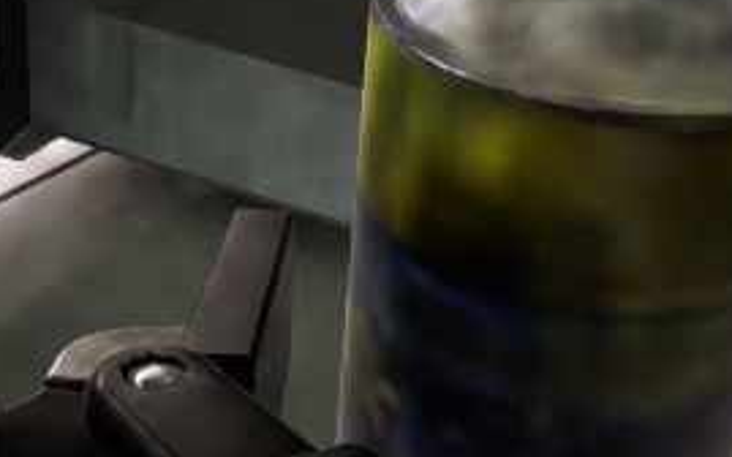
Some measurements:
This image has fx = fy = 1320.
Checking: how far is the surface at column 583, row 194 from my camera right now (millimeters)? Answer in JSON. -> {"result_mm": 138}
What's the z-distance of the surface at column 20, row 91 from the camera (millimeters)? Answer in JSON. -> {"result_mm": 376}
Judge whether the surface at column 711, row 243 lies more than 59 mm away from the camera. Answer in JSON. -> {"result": true}
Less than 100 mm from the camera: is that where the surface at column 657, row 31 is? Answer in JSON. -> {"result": false}
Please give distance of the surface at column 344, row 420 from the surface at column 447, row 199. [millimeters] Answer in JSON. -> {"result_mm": 48}
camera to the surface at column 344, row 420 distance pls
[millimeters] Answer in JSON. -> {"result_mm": 183}
